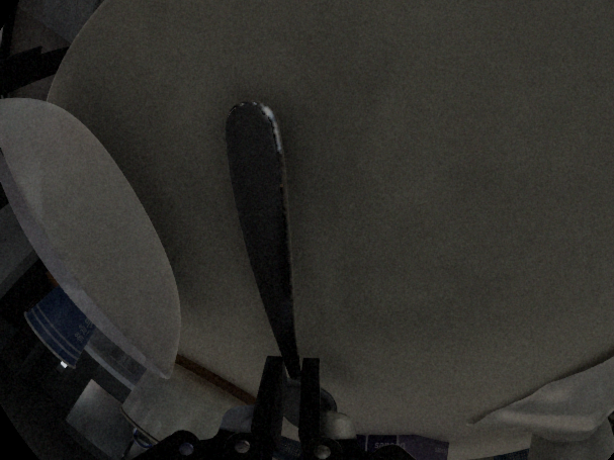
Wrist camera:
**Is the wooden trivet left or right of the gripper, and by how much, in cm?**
left 11.2 centimeters

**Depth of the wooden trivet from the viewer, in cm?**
roughly 26.4 centimeters

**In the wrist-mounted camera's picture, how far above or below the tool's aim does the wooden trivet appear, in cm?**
down 19.0 centimeters

